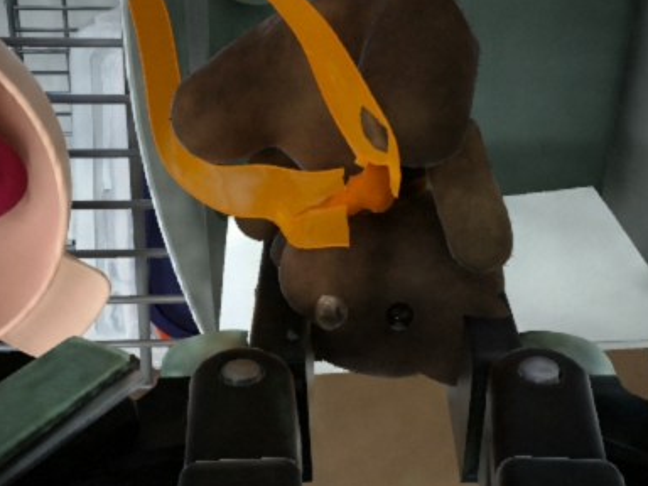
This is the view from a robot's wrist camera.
The surface at (x=584, y=456) and the surface at (x=453, y=14) sit about 5.6 cm from each other.
The surface at (x=421, y=93) and the surface at (x=606, y=85) sit about 17.0 cm from each other.
From the camera's viewpoint, the farther of the surface at (x=606, y=85) and the surface at (x=540, y=432) is the surface at (x=606, y=85).
The photo places the surface at (x=444, y=380) at a depth of 14.3 cm.
In the comparison between the surface at (x=421, y=93) and the surface at (x=572, y=220), the closer to the camera is the surface at (x=421, y=93).
The surface at (x=453, y=14) sits deeper in the scene than the surface at (x=584, y=456), by 2.0 cm.
